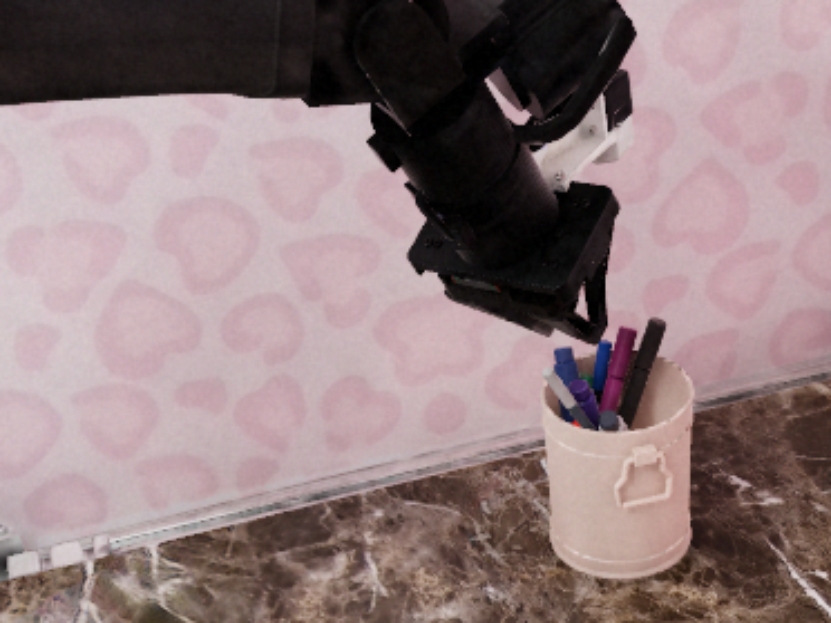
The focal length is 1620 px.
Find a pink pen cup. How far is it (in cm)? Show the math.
Pixel: (606, 532)
Endpoints: (547, 474), (690, 464)
Size in the image = √((690 − 547)² + (474 − 464)²) = 143 px
True size ≈ 8.7 cm
Distance from the camera = focal length × true size / size in the image = 1620 × 8.7 / 143 = 98.6 cm
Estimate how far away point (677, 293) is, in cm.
120.8
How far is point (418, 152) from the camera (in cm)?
77.3
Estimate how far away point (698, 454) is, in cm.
111.6
